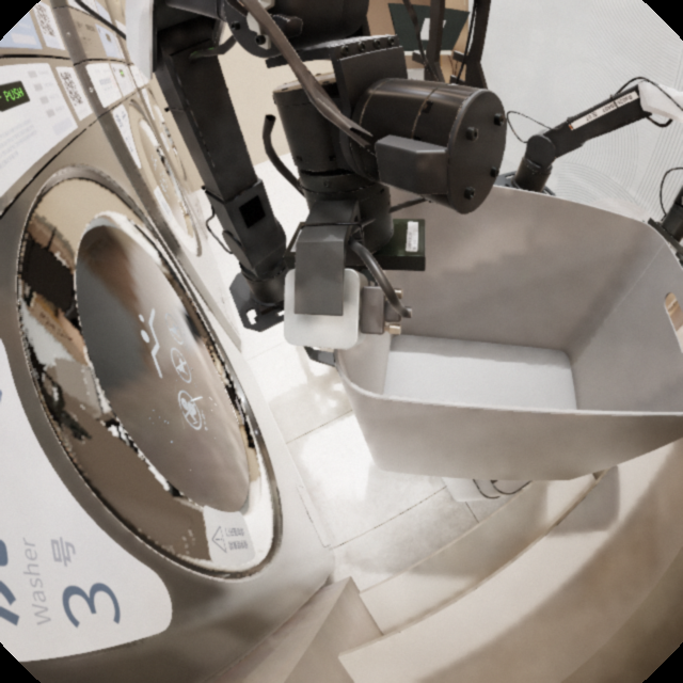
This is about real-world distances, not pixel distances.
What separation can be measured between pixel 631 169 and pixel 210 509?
122.1 centimetres

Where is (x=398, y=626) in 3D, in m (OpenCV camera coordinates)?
(0.139, 0.694, 0.530)

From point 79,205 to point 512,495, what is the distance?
41.24 inches

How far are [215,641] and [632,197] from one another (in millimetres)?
1256

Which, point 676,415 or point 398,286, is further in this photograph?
point 398,286

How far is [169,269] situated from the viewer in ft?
1.654

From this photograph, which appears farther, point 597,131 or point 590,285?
point 597,131

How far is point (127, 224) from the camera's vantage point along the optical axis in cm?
35.7

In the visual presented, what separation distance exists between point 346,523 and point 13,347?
2.677 feet

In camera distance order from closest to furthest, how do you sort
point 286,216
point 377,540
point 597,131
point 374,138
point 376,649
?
1. point 374,138
2. point 376,649
3. point 597,131
4. point 377,540
5. point 286,216

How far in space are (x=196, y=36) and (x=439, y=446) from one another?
42.3cm

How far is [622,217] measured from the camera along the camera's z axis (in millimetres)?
247

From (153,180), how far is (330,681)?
960mm

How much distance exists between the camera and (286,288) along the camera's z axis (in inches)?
6.54

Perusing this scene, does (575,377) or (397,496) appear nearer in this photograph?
(575,377)

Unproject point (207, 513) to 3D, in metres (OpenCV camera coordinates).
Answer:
(-0.119, 0.153, 0.233)

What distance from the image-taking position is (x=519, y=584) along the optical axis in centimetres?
27.7

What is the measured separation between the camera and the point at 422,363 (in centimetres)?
49.5

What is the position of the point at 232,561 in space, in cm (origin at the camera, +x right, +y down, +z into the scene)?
(-10.1, 20.4, 22.8)

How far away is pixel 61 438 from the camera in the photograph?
0.122 meters

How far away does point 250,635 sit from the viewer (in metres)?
0.180

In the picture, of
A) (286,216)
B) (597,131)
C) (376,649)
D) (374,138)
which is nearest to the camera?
(374,138)

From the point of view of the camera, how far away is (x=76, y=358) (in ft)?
0.518
